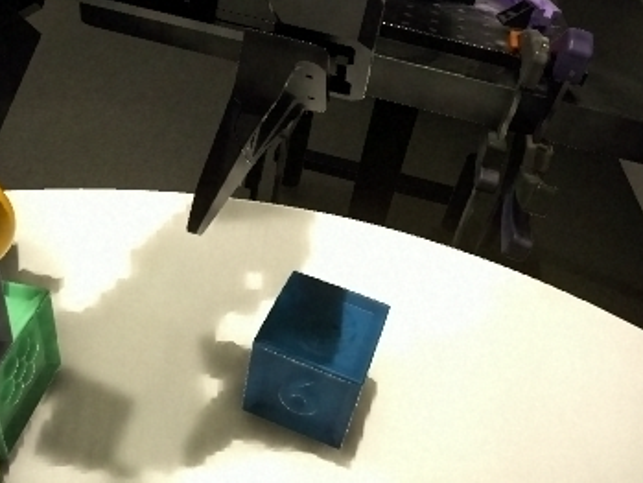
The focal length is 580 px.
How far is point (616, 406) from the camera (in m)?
0.34
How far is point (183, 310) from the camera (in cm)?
33.7
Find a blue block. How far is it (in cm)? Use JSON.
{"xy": [334, 360], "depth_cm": 26.5}
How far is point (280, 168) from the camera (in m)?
0.54
